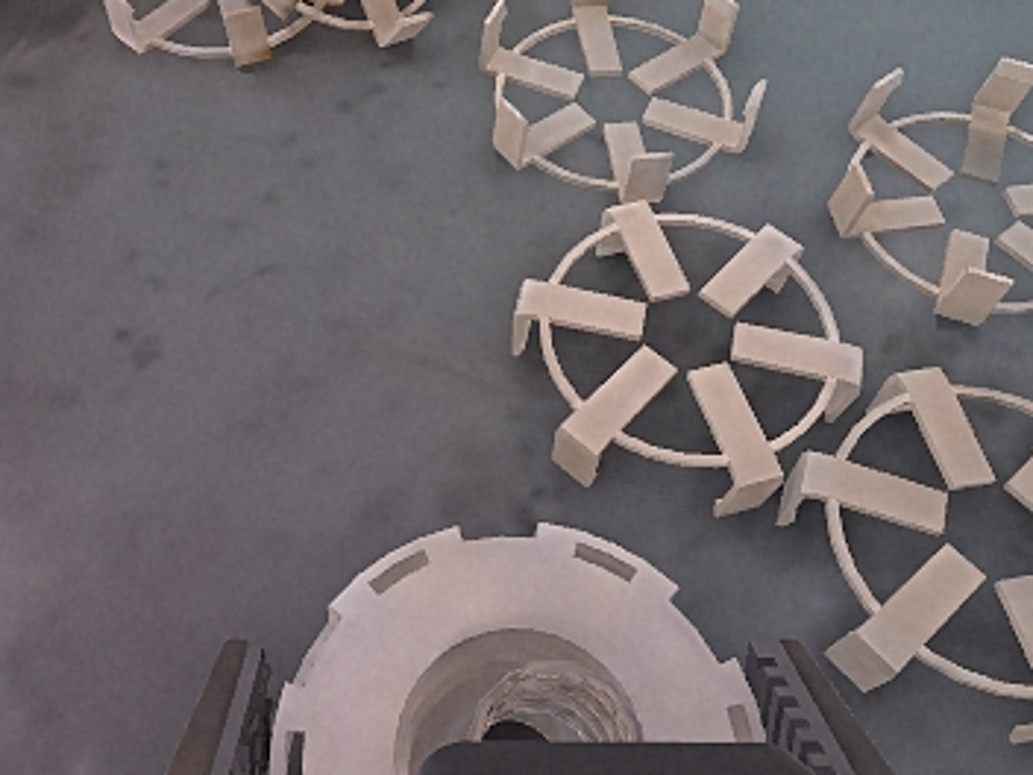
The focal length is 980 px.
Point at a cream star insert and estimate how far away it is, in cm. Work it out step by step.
Location: (538, 297)
Endpoints: (513, 319), (859, 395)
Size in the image = √((859 - 513)² + (395 - 319)²) = 354 px
True size ≈ 6.4 cm
Depth = focal length · true size / size in the image = 980 · 6.4 / 354 = 17.7 cm
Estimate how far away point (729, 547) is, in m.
0.175
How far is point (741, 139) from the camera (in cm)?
21.6
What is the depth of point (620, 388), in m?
0.174
